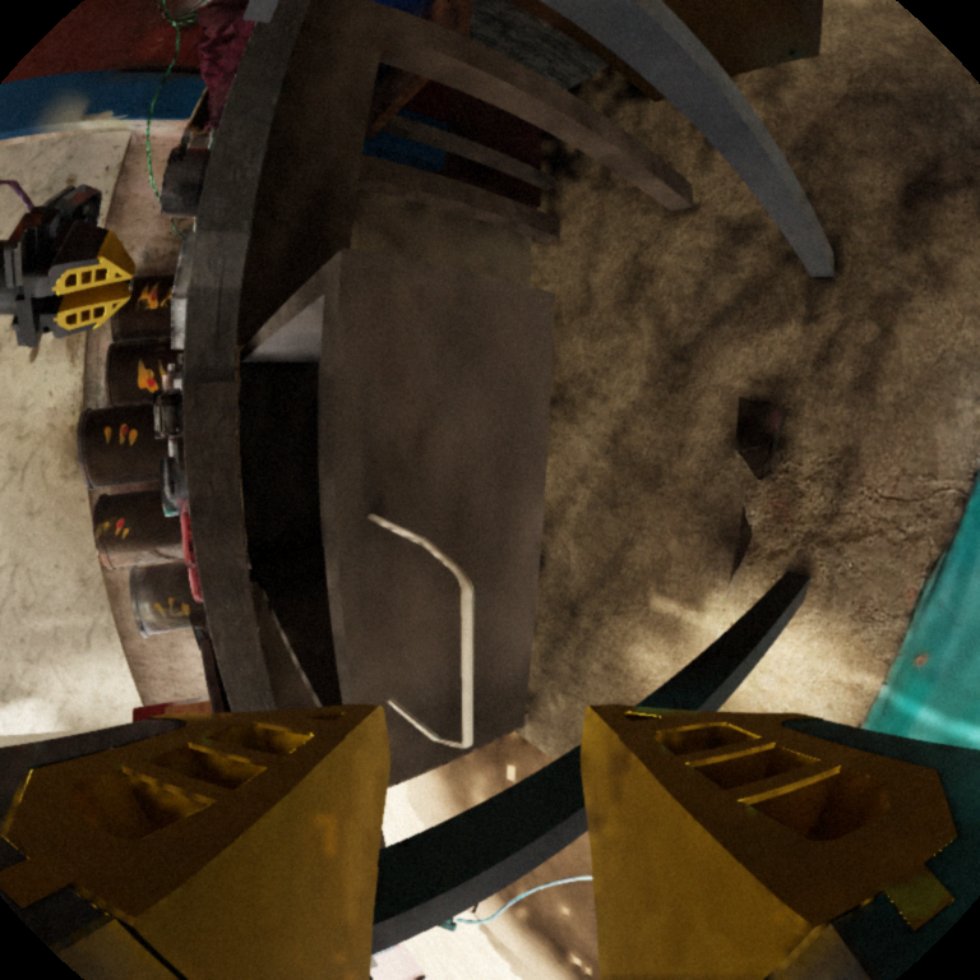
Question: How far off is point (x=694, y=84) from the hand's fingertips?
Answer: 38.0 centimeters

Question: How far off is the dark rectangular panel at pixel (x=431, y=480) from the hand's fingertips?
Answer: 7.9 centimeters

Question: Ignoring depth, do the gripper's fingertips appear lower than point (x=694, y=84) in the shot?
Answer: yes

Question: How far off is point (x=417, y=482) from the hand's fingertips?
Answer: 7.7 centimeters

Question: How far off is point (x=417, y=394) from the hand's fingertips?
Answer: 9.0 centimeters

